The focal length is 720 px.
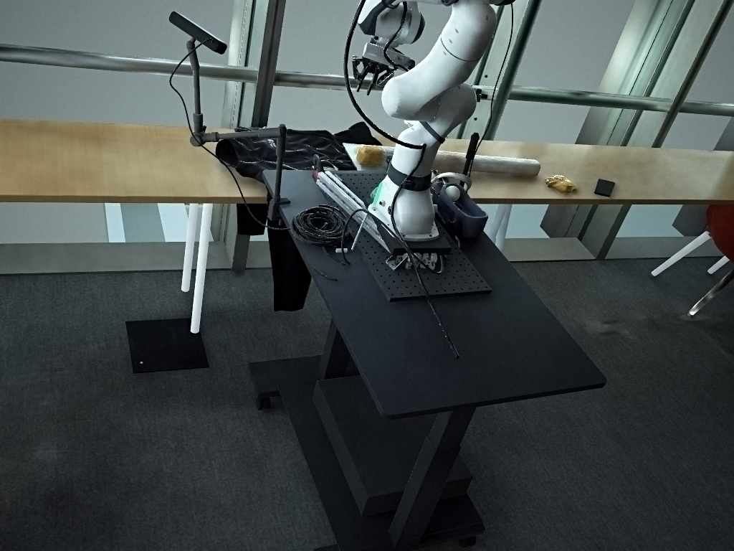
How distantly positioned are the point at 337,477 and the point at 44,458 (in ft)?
2.907

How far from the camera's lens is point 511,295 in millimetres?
1941

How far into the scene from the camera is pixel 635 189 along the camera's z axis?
9.899ft

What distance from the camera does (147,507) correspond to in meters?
2.127

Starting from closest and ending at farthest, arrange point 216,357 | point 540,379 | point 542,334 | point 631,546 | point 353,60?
point 540,379
point 542,334
point 353,60
point 631,546
point 216,357

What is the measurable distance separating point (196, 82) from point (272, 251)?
2.347 ft

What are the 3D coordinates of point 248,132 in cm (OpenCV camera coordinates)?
(-31.6, -38.1, 192.7)

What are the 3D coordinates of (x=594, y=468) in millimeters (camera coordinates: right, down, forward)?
(836, 707, 2654)

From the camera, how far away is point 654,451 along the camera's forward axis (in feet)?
9.170

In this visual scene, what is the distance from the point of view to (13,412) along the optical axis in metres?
2.292

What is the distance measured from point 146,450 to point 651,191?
7.299ft

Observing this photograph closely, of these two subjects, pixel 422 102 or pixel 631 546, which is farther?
pixel 631 546

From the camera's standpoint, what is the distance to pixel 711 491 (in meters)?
2.691

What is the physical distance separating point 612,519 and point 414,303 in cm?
124.4

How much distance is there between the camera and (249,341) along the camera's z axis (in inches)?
109.75

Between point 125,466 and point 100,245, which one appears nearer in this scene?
point 125,466

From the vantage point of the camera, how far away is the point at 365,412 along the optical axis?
92.76 inches

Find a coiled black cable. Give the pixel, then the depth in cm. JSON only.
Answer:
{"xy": [330, 235], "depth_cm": 191.2}
